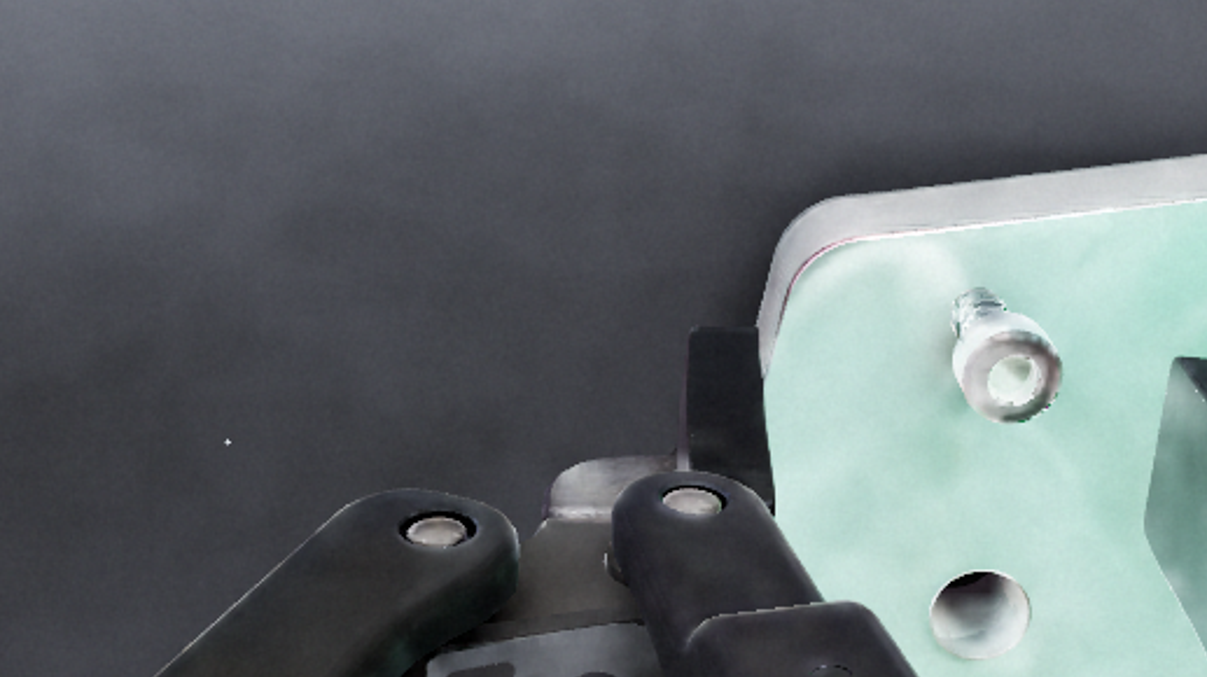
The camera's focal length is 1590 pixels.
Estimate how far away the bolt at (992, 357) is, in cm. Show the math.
Actual span: about 1.2 cm
Endpoints: (957, 375), (1045, 331)
Span in pixels = sqrt((1045 - 957)^2 + (375 - 331)^2) = 98 px
Distance = focal length * actual span / span in pixels = 1590 * 1.2 / 98 = 19.5 cm
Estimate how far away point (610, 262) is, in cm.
23.3
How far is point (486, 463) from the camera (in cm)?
24.2
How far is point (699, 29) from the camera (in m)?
0.222
